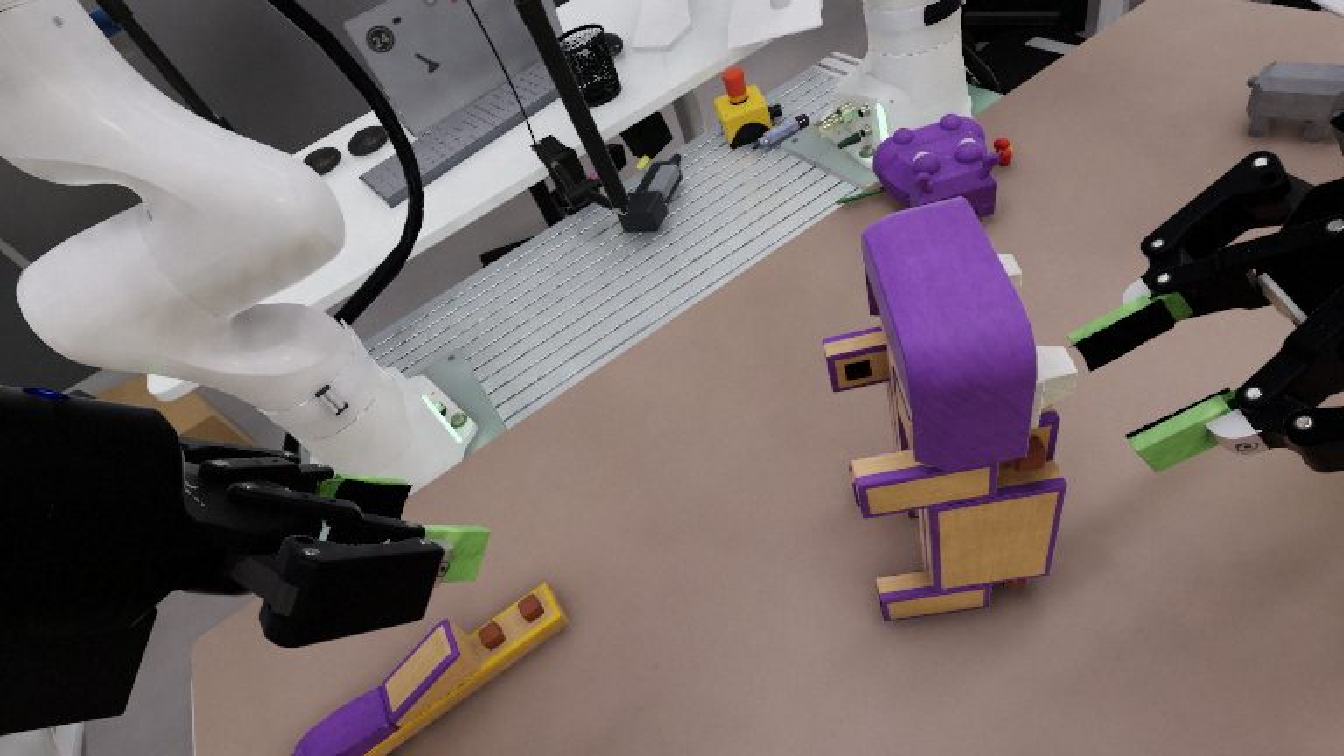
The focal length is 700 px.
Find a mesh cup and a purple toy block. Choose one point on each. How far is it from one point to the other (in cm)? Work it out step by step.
Mesh cup: at (613, 88), depth: about 113.0 cm
Purple toy block: at (926, 296), depth: about 28.3 cm
Offset in the image plane: about 47.6 cm
Depth offset = 113.0 - 28.3 = 84.7 cm
Straight-line distance = sqrt(offset in the image plane^2 + depth offset^2) = sqrt(47.6^2 + 84.7^2) = 97.2 cm
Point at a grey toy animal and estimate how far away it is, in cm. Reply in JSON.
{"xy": [1278, 79], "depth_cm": 58.0}
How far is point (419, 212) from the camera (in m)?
0.804
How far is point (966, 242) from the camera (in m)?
0.297
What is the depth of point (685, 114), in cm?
145.8
